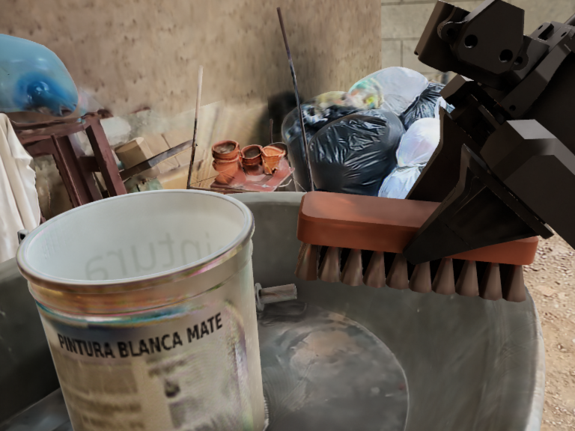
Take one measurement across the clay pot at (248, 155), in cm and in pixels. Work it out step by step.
Real span ~ 11.1 cm
Edges: (250, 145), (253, 175)
Apparent span = sqrt((253 - 250)**2 + (175 - 145)**2) = 30 px
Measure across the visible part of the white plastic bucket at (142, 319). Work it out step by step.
Real span ~ 15.5 cm
Edges: (40, 319), (255, 307)
Apparent span = sqrt((255 - 40)**2 + (319 - 307)**2) = 215 px
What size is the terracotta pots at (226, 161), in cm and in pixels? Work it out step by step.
Real span ~ 16.1 cm
Edges: (222, 139), (232, 186)
Apparent span = sqrt((232 - 222)**2 + (186 - 139)**2) = 48 px
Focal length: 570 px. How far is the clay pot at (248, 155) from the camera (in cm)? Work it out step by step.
Distance = focal length * real span / apparent span = 570 * 11.1 / 30 = 210.9 cm
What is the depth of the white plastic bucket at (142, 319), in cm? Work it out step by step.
Distance = focal length * real span / apparent span = 570 * 15.5 / 215 = 41.1 cm
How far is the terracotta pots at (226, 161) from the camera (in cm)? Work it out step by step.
Distance = focal length * real span / apparent span = 570 * 16.1 / 48 = 191.2 cm
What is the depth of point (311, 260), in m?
0.344
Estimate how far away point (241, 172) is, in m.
1.928
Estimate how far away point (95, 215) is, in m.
0.501
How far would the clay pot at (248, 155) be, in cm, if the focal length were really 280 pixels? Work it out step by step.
Distance = focal length * real span / apparent span = 280 * 11.1 / 30 = 103.6 cm
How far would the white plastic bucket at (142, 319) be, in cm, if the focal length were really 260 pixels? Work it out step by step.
Distance = focal length * real span / apparent span = 260 * 15.5 / 215 = 18.7 cm
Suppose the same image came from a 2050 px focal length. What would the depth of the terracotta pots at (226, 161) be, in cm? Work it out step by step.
Distance = focal length * real span / apparent span = 2050 * 16.1 / 48 = 687.6 cm
